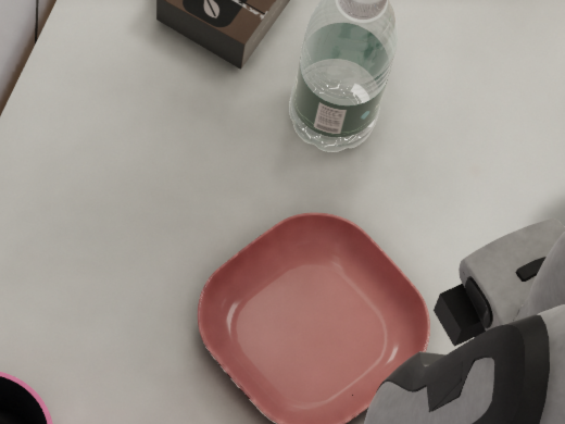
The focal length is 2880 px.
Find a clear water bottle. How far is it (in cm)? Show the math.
Pixel: (355, 87)
Edge pixels: (298, 61), (386, 83)
Size in pixels = √((386 - 298)² + (83 - 61)²) = 91 px
True size ≈ 5.7 cm
Distance = focal length · true size / size in pixels = 2880 · 5.7 / 91 = 180.4 cm
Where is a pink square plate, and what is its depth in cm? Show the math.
Pixel: (306, 349)
Edge pixels: (238, 386), (387, 254)
Size in pixels = √((387 - 238)² + (386 - 254)²) = 199 px
True size ≈ 13.0 cm
Distance = focal length · true size / size in pixels = 2880 · 13.0 / 199 = 188.1 cm
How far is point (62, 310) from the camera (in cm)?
183.4
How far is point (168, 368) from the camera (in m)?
1.824
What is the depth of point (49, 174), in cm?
186.7
